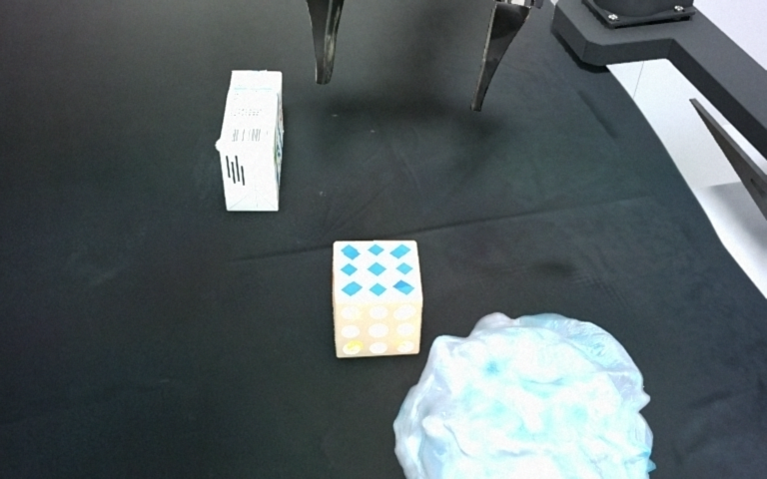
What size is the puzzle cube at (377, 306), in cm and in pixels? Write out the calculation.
Real size ~ 7.6 cm
Edge pixels: (377, 241), (377, 355)
Size in the image = 355 - 241 = 114 px
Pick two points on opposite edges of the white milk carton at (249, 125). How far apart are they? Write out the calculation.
Real size ~ 12.0 cm
Edge pixels: (244, 210), (253, 70)
Size in the image = sqrt((253 - 244)**2 + (210 - 70)**2) = 140 px
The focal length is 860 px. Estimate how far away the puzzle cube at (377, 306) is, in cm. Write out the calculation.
Distance from the camera = focal length * real size / size in the image = 860 * 7.6 / 114 = 57.3 cm
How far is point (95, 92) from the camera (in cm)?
79.7
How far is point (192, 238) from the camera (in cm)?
65.9
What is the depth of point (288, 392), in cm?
55.6
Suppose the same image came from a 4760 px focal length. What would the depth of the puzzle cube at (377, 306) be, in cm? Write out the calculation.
Distance from the camera = focal length * real size / size in the image = 4760 * 7.6 / 114 = 317.3 cm
